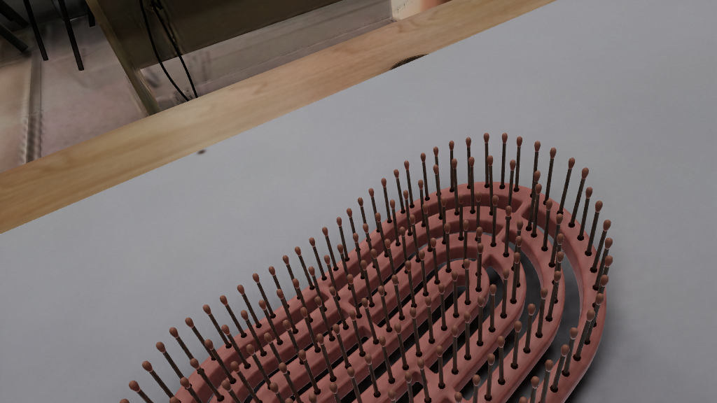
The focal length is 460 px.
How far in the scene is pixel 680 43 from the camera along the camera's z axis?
0.227 metres

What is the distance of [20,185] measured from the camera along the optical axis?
26.0 centimetres

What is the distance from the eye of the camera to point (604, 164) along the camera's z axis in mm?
169

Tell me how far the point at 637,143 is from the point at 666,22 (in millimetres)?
117

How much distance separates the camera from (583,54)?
23.3 centimetres

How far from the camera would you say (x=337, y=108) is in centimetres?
23.1

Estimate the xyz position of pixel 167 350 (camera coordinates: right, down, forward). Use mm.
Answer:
(-56, 44, 136)

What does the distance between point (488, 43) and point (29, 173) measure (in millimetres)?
274

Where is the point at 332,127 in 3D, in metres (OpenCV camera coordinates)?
(-0.012, -0.035, 0.218)

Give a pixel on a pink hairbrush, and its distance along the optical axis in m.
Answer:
[287,324], 0.105 m

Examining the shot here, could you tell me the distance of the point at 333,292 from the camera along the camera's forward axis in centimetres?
11.2

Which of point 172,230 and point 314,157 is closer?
point 172,230

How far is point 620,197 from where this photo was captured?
15.5 centimetres

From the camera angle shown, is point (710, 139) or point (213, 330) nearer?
point (213, 330)

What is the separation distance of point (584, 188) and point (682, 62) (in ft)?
0.349

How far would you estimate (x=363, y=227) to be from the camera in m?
0.127

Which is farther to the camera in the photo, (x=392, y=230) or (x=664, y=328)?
(x=392, y=230)

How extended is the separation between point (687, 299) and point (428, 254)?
0.227ft
